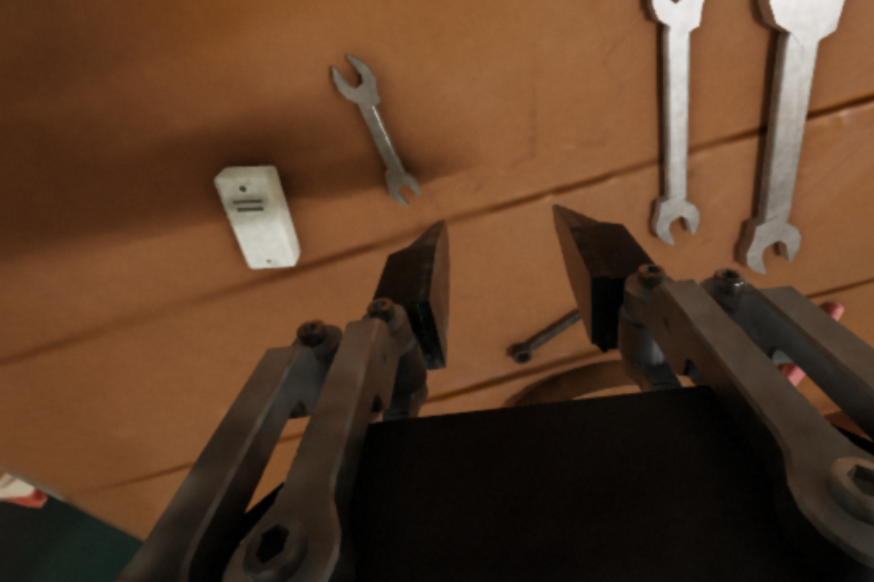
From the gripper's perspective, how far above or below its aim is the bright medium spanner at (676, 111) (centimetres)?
up: 3 centimeters
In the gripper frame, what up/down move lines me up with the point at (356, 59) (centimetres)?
up: 5 centimeters
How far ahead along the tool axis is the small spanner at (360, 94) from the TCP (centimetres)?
4 centimeters
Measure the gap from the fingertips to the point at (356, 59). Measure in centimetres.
8 centimeters
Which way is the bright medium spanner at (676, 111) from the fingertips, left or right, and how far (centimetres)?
right: 8 centimeters
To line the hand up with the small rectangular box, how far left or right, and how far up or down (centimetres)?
left: 10 centimeters, then down: 2 centimeters
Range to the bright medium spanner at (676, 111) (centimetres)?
18 centimeters
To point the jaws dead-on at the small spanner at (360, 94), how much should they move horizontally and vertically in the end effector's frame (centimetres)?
left: 5 centimeters, then up: 4 centimeters
